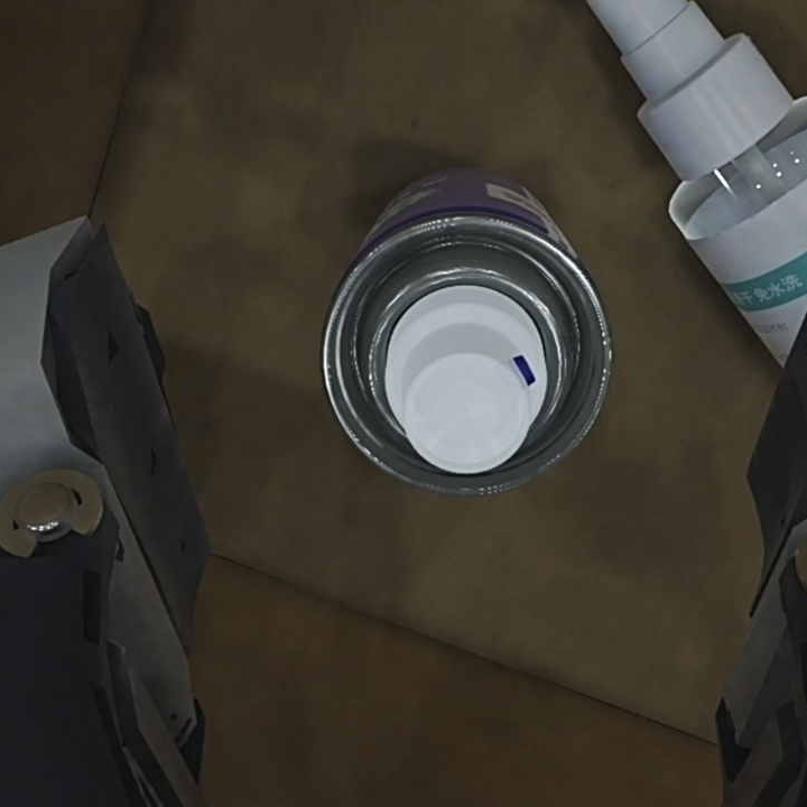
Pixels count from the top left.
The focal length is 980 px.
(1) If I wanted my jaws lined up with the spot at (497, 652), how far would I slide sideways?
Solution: Should be 1.8 centimeters right.
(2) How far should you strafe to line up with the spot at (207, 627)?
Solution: Something like 5.4 centimeters left.
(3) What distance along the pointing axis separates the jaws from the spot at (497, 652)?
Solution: It's 3.0 centimeters.
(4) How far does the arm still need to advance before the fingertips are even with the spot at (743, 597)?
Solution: Roughly 4.0 centimeters ahead of the tips.
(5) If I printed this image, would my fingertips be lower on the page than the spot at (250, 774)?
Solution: No.
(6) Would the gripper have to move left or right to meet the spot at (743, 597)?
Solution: right
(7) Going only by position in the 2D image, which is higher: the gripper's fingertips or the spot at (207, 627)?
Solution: In the 2D image, the gripper's fingertips appear higher than the spot at (207, 627).
